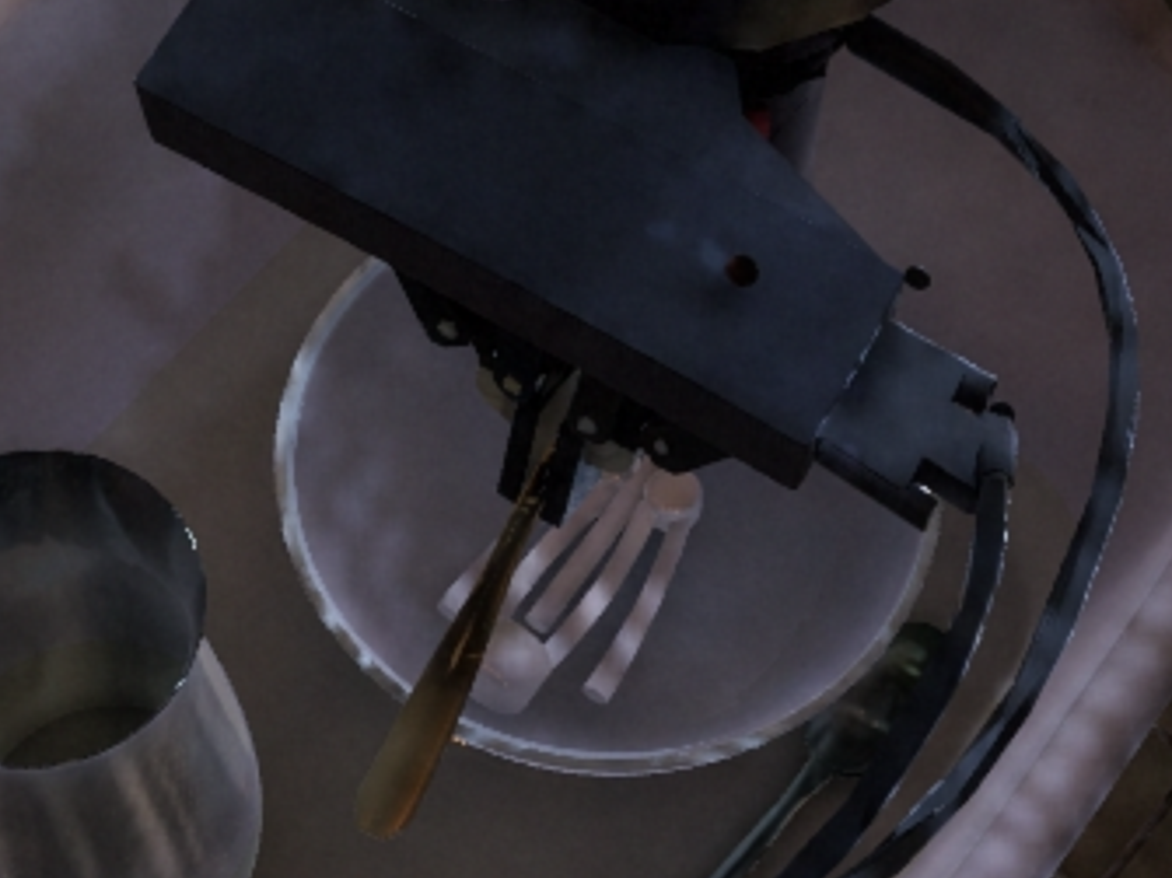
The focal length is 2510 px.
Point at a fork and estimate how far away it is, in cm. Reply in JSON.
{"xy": [425, 750], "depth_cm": 59.9}
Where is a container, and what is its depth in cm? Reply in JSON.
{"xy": [71, 561], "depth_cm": 62.3}
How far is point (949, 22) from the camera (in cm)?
61.7
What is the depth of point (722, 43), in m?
0.44
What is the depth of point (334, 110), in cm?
42.9
